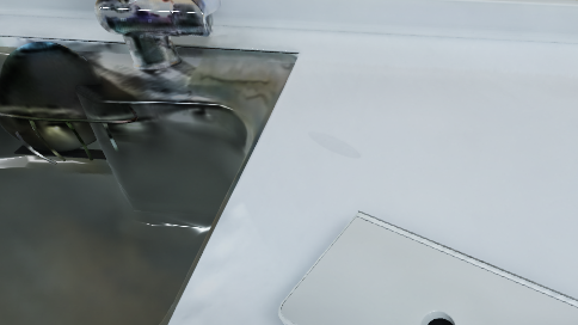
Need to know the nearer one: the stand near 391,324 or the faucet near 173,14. That's the stand.
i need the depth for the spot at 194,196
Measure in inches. The depth is 23.9 in.
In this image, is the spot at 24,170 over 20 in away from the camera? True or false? true
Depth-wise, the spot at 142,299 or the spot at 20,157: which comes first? The nearer one is the spot at 142,299.
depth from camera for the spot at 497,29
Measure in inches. Approximately 22.1 in.
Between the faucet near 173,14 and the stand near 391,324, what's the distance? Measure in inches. They're about 18.2 in apart.
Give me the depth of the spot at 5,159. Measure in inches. 31.1 in.
